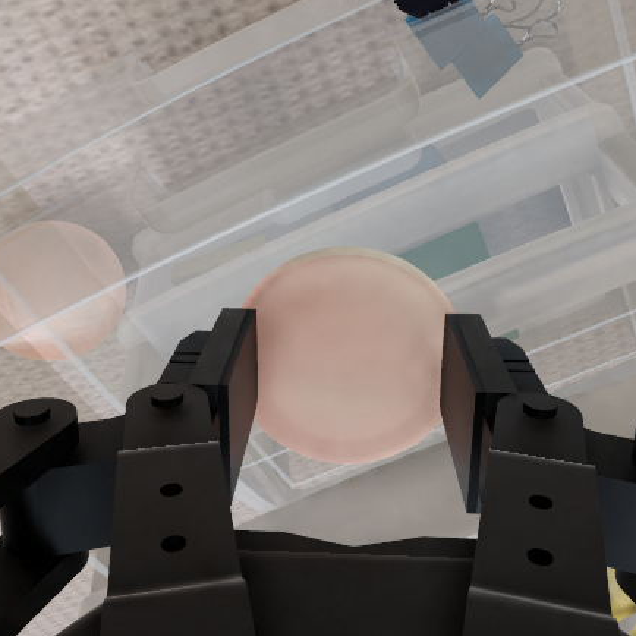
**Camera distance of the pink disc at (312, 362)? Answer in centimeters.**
15.6 centimeters

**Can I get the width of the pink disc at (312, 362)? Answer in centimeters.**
3.8 centimeters

